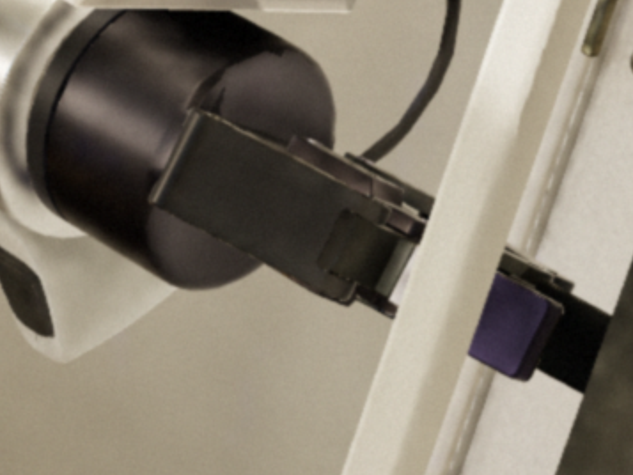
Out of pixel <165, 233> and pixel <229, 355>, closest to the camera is pixel <165, 233>.
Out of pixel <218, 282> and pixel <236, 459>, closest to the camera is pixel <218, 282>.
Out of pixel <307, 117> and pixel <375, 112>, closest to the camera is pixel <307, 117>.
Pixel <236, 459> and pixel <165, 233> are 4.6 feet apart.
